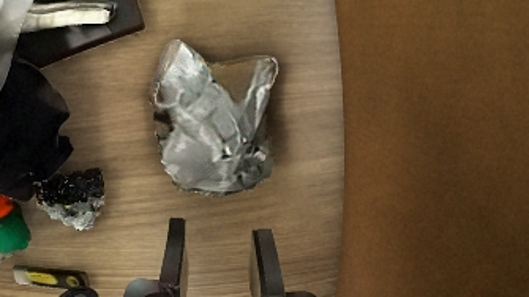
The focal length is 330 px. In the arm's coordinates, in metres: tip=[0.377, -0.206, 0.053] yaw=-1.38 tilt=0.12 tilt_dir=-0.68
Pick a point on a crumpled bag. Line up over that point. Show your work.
Crumpled bag: pixel (202, 98)
Going straight down, the gripper lands at: (206, 133)
Offset right in the image ≈ -0.001 m
Offset up in the image ≈ 0.025 m
Image right, in the arm's axes = (cos(yaw), sin(yaw)) = (cos(-1.38), sin(-1.38)) = (0.190, -0.982)
Image up, in the arm's axes = (-sin(yaw), cos(yaw)) = (0.982, 0.190)
Move = offset right × image right + offset up × image up = -0.001 × (0.190, -0.982) + 0.025 × (0.982, 0.190) = (0.024, 0.006) m
New position = tip + move = (0.377, -0.206) + (0.024, 0.006) = (0.401, -0.200) m
Length of the move = √(0.024² + 0.006²) = 0.025 m
Lined up before the move (within 0.02 m)? 0.025 ≥ 0.02, so no
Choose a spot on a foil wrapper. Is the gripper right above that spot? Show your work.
Foil wrapper: pixel (56, 198)
Going straight down, the gripper lands at: (206, 133)
Offset right in the image ≈ -0.145 m
Offset up in the image ≈ -0.064 m
Image right, in the arm's axes = (cos(yaw), sin(yaw)) = (cos(-1.38), sin(-1.38)) = (0.190, -0.982)
Image up, in the arm's axes = (-sin(yaw), cos(yaw)) = (0.982, 0.190)
Move = offset right × image right + offset up × image up = -0.145 × (0.190, -0.982) + (-0.064) × (0.982, 0.190) = (-0.090, 0.130) m
New position = tip + move = (0.377, -0.206) + (-0.090, 0.130) = (0.287, -0.076) m
Length of the move = √((-0.090)² + 0.130²) = 0.158 m
Lined up (within 0.02 m)? 0.158 ≥ 0.02, so no
